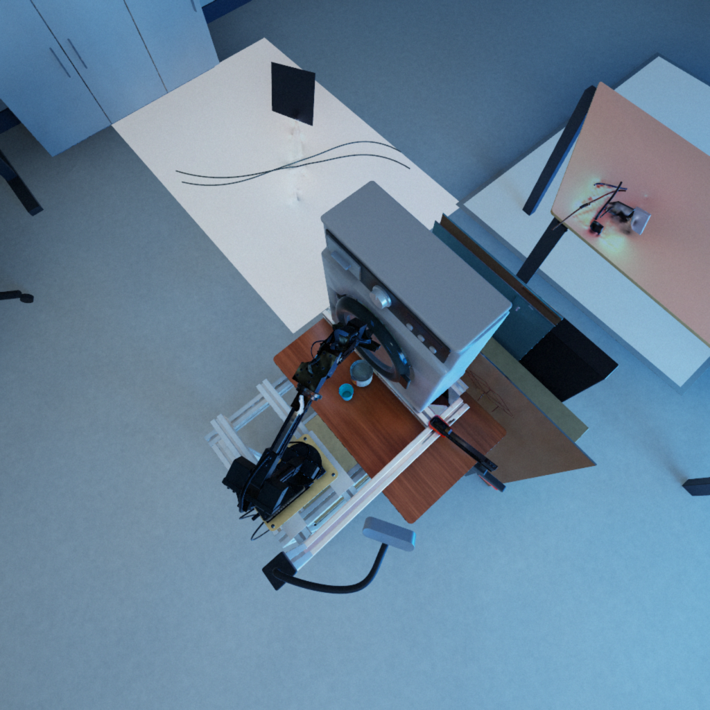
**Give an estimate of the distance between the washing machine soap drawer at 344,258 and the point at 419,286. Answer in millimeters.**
approx. 177 mm

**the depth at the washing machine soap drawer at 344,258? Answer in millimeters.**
approx. 845 mm

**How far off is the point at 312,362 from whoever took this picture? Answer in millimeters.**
approx. 699 mm

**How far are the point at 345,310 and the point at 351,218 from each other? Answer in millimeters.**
approx. 218 mm

